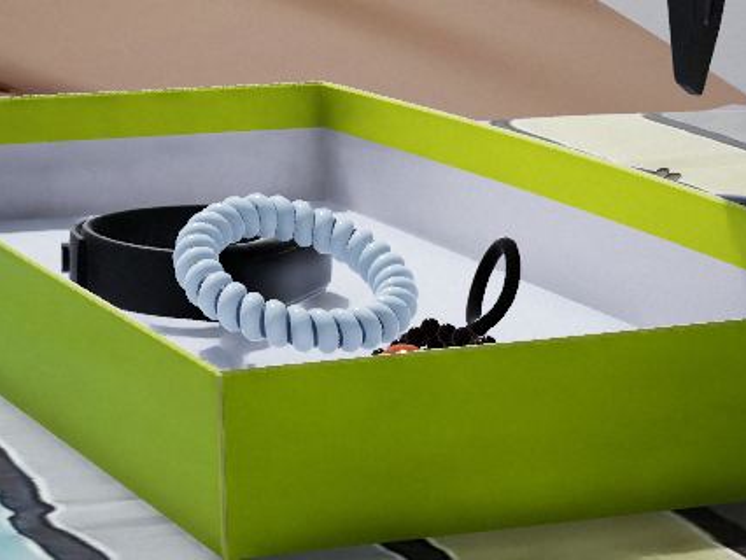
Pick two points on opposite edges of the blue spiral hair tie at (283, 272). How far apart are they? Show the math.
Physical size ~ 5.2 cm
Opposite edges: (175, 250), (416, 301)
Apparent size = sqrt((416 - 175)**2 + (301 - 250)**2) = 246 px
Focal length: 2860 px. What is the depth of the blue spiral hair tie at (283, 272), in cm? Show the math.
Distance from the camera = focal length * physical size / apparent size = 2860 * 5.2 / 246 = 60.5 cm
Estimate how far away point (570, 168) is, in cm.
66.6
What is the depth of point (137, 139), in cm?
74.7
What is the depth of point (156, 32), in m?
1.38
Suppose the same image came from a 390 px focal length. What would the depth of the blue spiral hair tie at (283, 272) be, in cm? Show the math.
Distance from the camera = focal length * physical size / apparent size = 390 * 5.2 / 246 = 8.2 cm
